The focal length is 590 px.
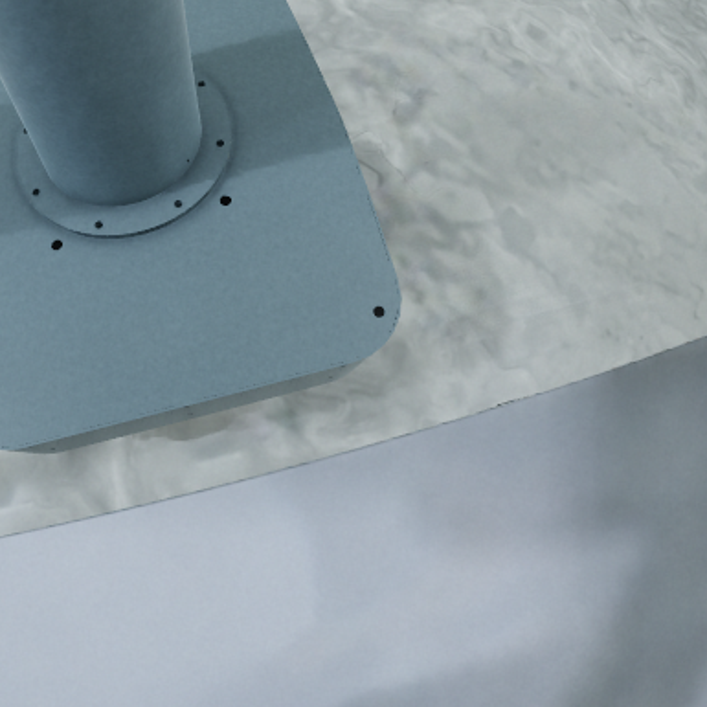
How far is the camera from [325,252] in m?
0.617

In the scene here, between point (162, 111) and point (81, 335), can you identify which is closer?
point (162, 111)

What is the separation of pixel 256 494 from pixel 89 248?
48.6cm

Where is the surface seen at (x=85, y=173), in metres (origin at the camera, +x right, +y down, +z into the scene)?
(-0.247, -0.176, 0.500)

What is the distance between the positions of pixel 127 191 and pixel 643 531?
534 mm

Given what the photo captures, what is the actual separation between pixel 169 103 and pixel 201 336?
0.754 ft

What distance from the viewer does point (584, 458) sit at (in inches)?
7.89

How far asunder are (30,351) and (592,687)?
1.831 ft

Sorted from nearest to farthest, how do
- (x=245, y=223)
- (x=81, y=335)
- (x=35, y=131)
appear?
(x=35, y=131), (x=81, y=335), (x=245, y=223)

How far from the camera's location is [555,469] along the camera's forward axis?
0.197 m

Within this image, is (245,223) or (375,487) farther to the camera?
(245,223)

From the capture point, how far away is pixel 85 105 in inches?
15.74

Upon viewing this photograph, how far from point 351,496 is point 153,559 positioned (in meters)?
0.064

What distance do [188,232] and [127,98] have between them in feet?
0.630

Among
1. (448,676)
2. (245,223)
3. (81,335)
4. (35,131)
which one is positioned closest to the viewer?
(448,676)

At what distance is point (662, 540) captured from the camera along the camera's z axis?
202mm

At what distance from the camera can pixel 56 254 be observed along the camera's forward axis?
1.824 ft

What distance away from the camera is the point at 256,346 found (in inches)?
22.90

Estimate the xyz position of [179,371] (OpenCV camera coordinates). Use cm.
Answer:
(-17.1, 1.8, 56.0)

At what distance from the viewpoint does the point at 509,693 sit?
0.587 ft

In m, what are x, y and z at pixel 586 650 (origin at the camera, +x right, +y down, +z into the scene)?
(0.091, 0.105, 0.188)

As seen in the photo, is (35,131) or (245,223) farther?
(245,223)

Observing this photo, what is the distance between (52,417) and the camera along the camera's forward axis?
52.4 cm
